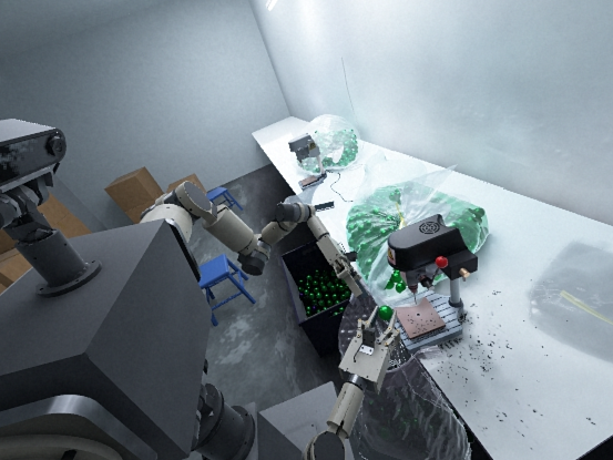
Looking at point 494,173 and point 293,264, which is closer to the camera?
point 494,173

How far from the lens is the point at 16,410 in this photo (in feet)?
0.773

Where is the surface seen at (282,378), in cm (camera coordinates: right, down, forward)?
(-13.5, 86.5, 149.8)

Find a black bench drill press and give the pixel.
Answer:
[438, 252]

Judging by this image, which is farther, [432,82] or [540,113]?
[432,82]

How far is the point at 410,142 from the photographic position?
1.629 meters

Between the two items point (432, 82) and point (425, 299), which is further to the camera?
point (432, 82)

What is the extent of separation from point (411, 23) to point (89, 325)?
5.289 ft

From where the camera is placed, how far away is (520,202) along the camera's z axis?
1022 mm

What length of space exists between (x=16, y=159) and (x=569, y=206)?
4.665 ft

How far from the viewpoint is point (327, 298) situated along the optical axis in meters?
1.743

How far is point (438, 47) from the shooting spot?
1116 millimetres

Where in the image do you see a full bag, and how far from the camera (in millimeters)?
(339, 135), 1915 millimeters

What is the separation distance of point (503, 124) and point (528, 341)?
833 millimetres

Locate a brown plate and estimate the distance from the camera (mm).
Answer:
(419,314), 763 mm

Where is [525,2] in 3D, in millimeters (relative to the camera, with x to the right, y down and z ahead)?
(687, -707, 753)

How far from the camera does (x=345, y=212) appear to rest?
142.6 centimetres

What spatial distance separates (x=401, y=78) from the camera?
1.433 meters

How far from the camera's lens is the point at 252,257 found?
89.7 cm

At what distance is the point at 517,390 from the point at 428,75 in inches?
52.56
